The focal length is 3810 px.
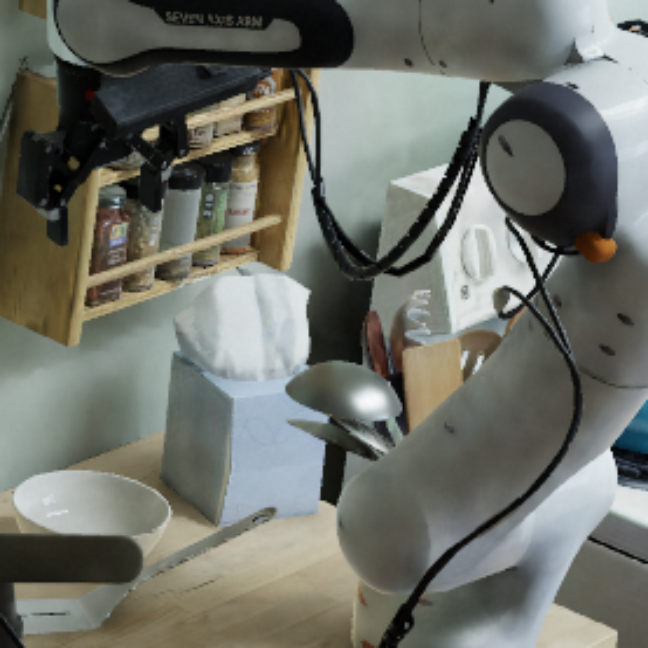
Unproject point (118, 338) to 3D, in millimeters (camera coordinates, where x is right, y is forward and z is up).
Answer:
(-196, 3618, -13)

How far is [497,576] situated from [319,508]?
729 millimetres

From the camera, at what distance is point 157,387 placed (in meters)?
3.699

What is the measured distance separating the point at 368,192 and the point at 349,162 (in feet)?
0.194

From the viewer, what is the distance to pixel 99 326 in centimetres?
358.7

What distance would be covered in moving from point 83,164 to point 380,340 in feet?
1.261

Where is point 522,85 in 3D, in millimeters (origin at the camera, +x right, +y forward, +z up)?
(142, 2711, 170)

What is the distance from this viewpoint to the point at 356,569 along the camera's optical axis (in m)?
2.799

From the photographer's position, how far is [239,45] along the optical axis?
108.79 inches

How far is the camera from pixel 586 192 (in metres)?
2.610

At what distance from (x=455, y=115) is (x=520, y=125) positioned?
53.68 inches

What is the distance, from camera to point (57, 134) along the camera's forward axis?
301.4cm

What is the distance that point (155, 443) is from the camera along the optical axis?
369.0 cm

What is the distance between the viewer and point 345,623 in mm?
3377

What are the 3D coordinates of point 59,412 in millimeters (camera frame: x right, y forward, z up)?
(-249, 3581, -84)

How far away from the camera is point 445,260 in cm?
373.6
